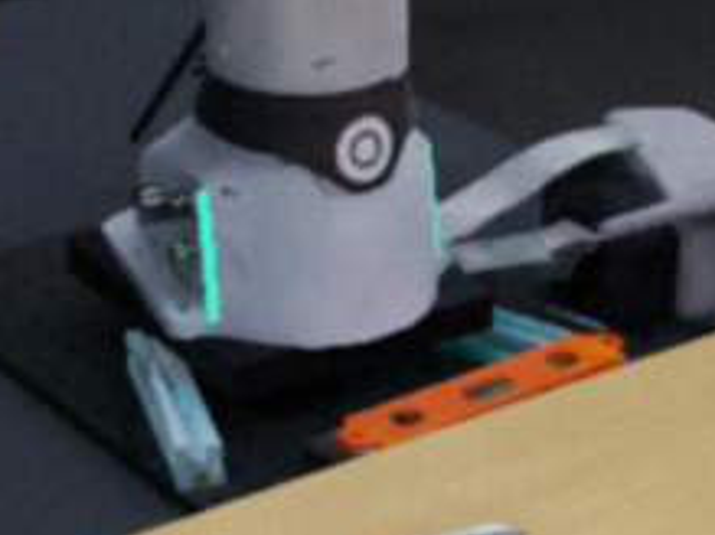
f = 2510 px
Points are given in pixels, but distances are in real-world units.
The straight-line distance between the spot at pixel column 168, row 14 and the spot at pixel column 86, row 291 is 56 centimeters.
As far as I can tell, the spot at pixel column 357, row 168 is 136 centimeters from the camera.
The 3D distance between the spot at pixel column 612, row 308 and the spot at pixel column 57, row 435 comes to 33 centimeters.
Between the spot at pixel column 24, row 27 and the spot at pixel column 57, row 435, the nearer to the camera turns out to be the spot at pixel column 57, row 435.
